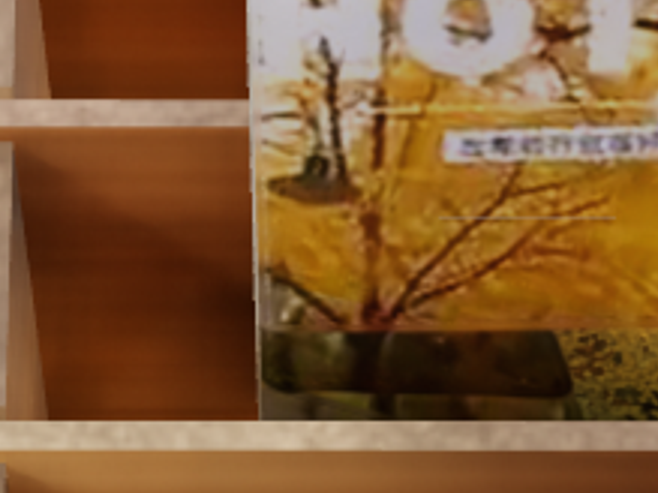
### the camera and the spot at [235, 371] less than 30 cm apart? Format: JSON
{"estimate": false}

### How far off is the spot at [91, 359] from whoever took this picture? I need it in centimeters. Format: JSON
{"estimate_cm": 36.5}

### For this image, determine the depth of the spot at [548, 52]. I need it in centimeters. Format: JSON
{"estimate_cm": 33.1}

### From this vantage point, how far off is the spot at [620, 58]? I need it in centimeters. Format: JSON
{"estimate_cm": 33.1}

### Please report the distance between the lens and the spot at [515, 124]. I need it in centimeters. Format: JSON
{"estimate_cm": 33.5}

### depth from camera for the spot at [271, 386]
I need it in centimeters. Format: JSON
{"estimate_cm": 35.2}

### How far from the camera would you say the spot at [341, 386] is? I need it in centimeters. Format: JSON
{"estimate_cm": 35.2}

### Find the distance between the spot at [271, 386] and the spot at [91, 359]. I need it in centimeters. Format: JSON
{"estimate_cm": 2.0}

